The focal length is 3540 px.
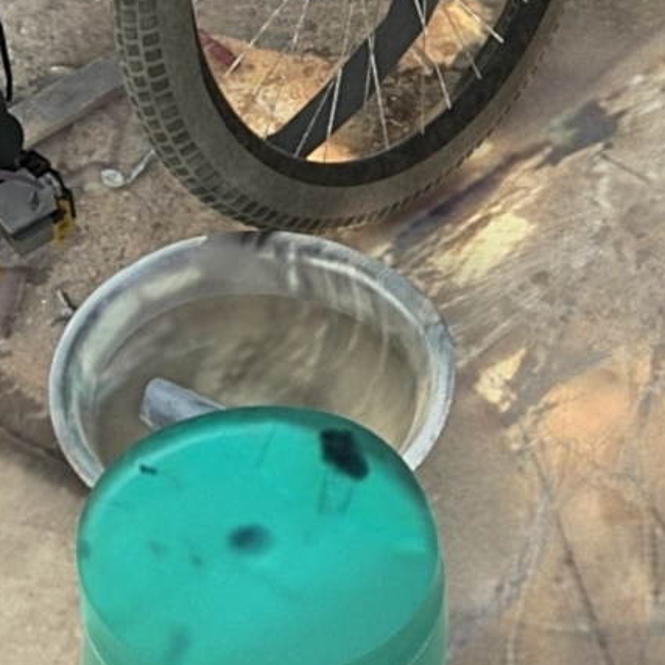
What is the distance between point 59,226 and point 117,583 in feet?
1.849

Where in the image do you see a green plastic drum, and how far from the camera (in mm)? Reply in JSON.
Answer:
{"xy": [267, 530], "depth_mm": 2987}

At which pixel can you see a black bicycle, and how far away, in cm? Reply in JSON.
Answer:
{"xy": [268, 170], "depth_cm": 343.1}

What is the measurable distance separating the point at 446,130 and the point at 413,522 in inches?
28.51

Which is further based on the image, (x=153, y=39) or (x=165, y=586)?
(x=153, y=39)

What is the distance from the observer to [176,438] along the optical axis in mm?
3060

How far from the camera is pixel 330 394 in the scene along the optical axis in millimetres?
3435

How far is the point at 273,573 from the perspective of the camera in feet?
9.696

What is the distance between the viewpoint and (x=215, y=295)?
3.492 m

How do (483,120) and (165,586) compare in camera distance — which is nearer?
(165,586)

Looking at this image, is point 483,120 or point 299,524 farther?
point 483,120

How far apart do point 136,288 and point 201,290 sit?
0.240 ft

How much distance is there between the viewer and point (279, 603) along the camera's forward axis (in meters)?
2.935

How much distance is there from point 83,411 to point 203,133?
0.948 ft

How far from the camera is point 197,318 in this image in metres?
3.485

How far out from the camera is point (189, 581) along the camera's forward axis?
9.680 ft

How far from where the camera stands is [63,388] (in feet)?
10.970

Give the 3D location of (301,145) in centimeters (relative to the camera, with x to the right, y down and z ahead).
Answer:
(-3.1, -18.3, 347.2)

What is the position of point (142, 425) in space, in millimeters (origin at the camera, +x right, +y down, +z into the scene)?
(-183, 90, 3406)
